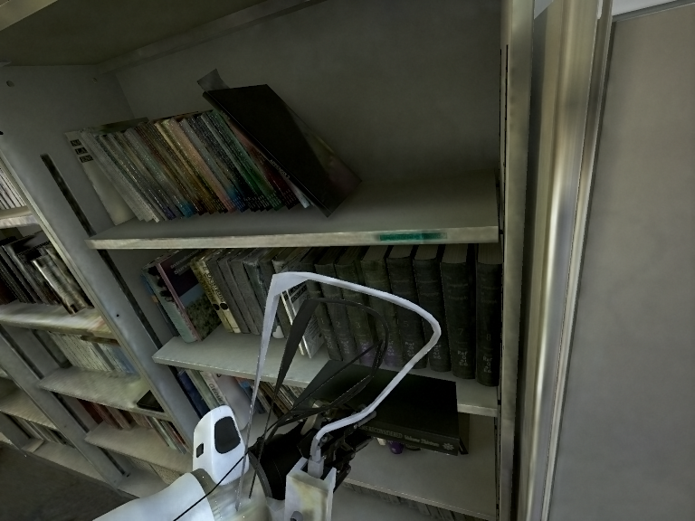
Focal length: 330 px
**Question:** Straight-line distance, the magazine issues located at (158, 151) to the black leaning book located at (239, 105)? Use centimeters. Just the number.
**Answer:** 27.2

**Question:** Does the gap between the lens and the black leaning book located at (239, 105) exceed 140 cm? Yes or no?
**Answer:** No

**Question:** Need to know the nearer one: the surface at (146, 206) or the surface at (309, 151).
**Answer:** surface at (309, 151)

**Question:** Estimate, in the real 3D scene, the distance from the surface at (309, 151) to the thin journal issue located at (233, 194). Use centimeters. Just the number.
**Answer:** 20.4

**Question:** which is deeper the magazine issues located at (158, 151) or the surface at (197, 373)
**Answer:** surface at (197, 373)

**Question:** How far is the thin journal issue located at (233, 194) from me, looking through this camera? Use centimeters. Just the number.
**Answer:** 75.6

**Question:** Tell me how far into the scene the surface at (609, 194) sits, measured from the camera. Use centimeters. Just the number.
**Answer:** 29.0

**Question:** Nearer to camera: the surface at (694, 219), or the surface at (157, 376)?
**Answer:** surface at (694, 219)

